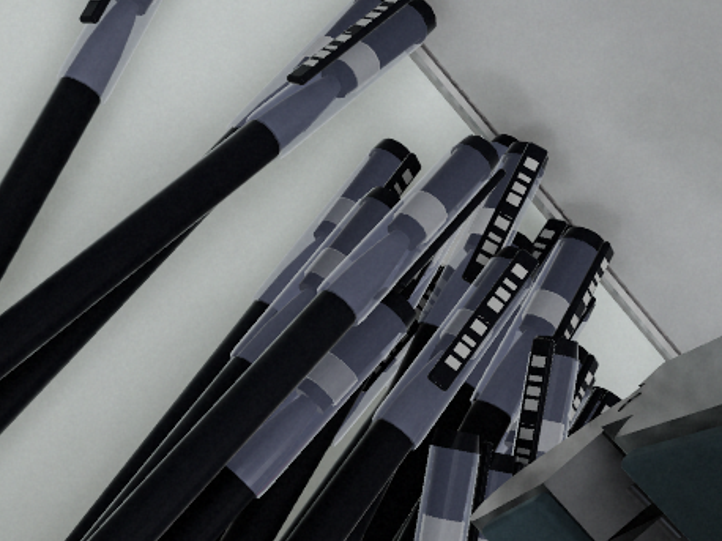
Query: What's the distance from my viewpoint to the spot at pixel (653, 385) (inches)?
Result: 5.8
Query: What's the distance from my viewpoint to the spot at pixel (543, 458) (inches)?
Result: 6.6
Query: What's the distance from my viewpoint to the spot at pixel (144, 485) (inches)?
Result: 7.7
Query: What's the distance from my viewpoint to the spot at pixel (711, 404) (inches)?
Result: 4.4
Query: What's the distance from my viewpoint to the spot at pixel (333, 298) (inches)?
Result: 8.6
